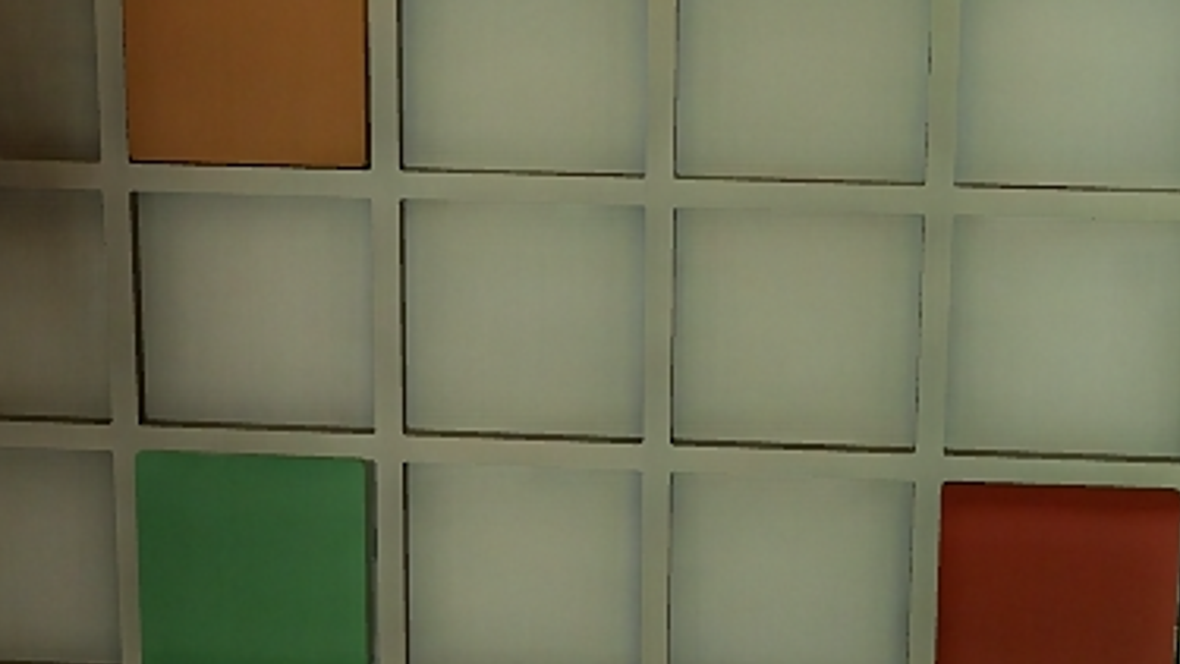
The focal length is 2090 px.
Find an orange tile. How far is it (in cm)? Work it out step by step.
Location: (256, 45)
Opposite edges: (125, 40), (368, 40)
Size in the image = 368 - 125 = 243 px
Physical size ≈ 2.6 cm
Depth = focal length * physical size / size in the image = 2090 * 2.6 / 243 = 22.4 cm
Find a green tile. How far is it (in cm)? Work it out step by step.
Location: (265, 568)
Opposite edges: (138, 564), (374, 564)
Size in the image = 374 - 138 = 236 px
Physical size ≈ 2.6 cm
Depth = focal length * physical size / size in the image = 2090 * 2.6 / 236 = 23.0 cm
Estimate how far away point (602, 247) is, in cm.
22.3
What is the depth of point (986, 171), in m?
0.22
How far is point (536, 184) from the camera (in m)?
0.22
